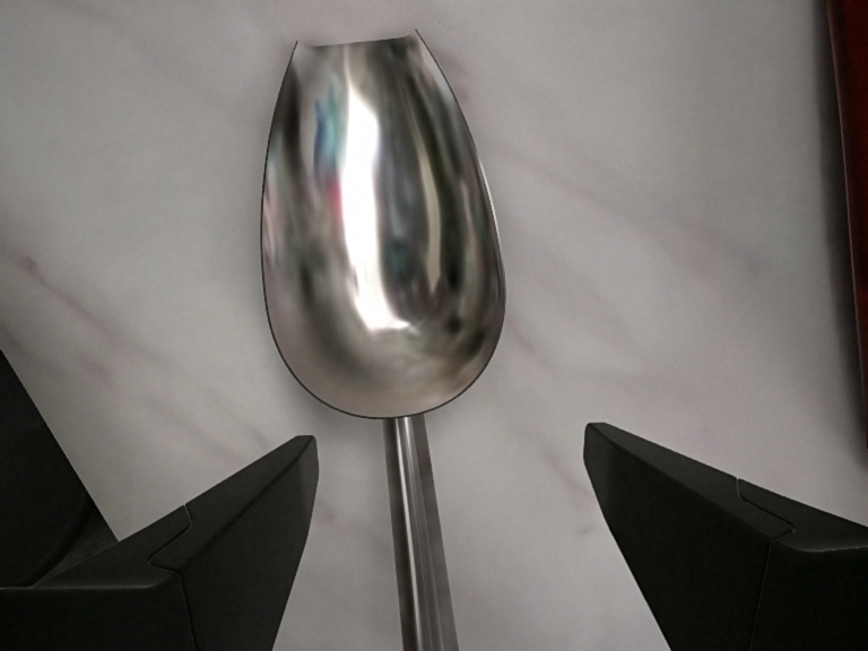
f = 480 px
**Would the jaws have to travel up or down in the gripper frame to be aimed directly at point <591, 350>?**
down

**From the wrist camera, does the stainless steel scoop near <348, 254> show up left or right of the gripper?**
left

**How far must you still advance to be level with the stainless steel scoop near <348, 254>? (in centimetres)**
13.9 cm

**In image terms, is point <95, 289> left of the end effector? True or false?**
true

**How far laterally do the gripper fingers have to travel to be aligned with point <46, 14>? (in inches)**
6.8 in to the left

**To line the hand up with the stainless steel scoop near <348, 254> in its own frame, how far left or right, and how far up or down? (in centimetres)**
4.1 cm to the left / 2.7 cm up

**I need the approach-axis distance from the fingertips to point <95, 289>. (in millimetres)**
125 mm

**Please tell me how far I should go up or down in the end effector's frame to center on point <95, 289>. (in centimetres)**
1.4 cm up

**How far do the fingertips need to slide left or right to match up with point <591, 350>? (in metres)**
0.087 m to the right

